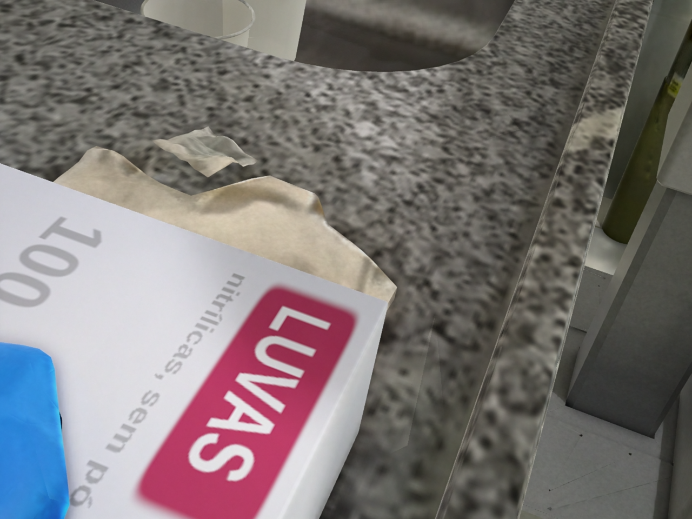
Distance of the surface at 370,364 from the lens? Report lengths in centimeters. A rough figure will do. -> 23 centimeters
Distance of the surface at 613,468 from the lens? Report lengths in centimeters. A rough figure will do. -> 108 centimeters
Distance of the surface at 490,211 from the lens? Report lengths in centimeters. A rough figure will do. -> 37 centimeters
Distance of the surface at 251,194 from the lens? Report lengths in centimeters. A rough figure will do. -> 34 centimeters
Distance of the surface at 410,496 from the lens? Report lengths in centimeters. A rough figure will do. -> 26 centimeters
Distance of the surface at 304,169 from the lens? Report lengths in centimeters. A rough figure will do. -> 37 centimeters
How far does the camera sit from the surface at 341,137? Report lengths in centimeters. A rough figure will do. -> 40 centimeters
